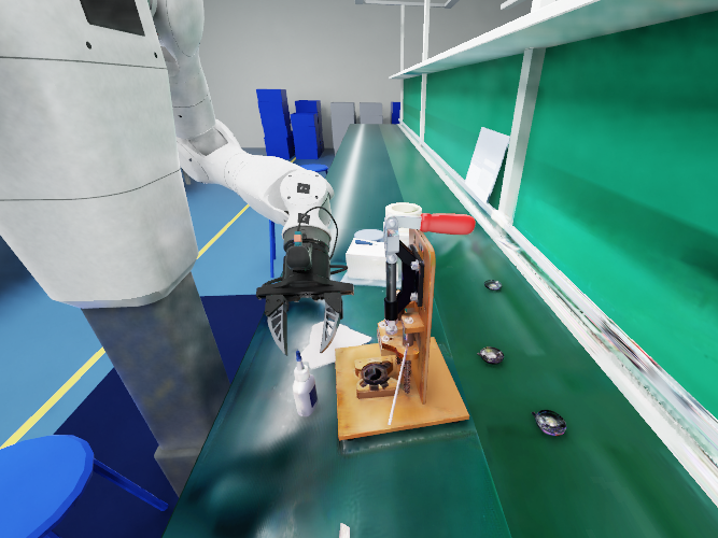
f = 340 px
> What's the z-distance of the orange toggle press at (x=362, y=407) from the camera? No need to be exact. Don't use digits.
forty-eight centimetres
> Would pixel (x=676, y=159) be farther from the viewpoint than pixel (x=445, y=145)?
no
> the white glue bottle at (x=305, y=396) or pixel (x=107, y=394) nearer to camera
the white glue bottle at (x=305, y=396)
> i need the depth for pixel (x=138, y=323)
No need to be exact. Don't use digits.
forty-eight centimetres
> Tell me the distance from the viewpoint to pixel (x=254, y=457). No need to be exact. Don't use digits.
forty-five centimetres
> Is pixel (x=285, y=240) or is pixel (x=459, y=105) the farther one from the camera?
pixel (x=459, y=105)
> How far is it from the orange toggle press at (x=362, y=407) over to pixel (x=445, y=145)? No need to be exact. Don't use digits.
one hundred ninety centimetres
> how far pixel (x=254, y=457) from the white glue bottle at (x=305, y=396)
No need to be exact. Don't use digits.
ten centimetres
